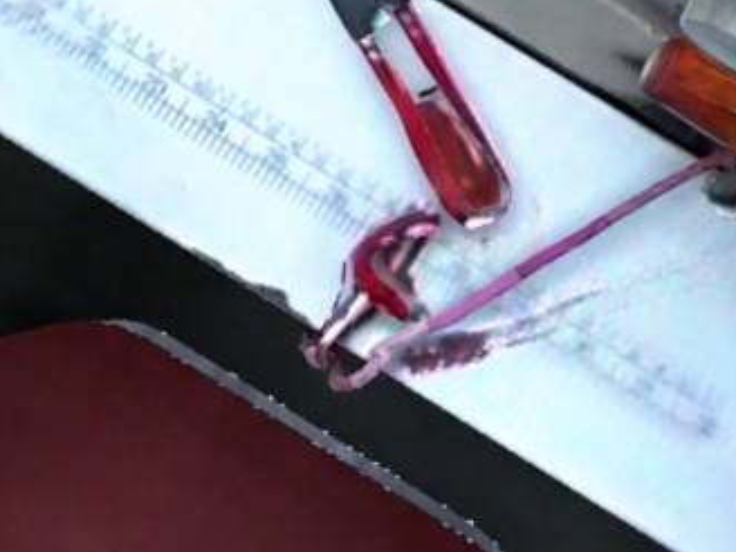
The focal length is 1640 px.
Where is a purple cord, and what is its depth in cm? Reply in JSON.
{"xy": [313, 353], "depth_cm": 57.5}
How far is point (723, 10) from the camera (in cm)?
44.6
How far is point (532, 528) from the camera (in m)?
1.27
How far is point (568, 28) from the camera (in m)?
0.59
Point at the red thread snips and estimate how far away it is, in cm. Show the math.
Position in the image: (458, 173)
Opposite edges: (381, 83), (439, 52)
Apparent size = √((439 − 381)² + (83 − 52)²) = 66 px
Real size ≈ 2.3 cm
Depth = focal length × real size ÷ apparent size = 1640 × 2.3 ÷ 66 = 57.2 cm
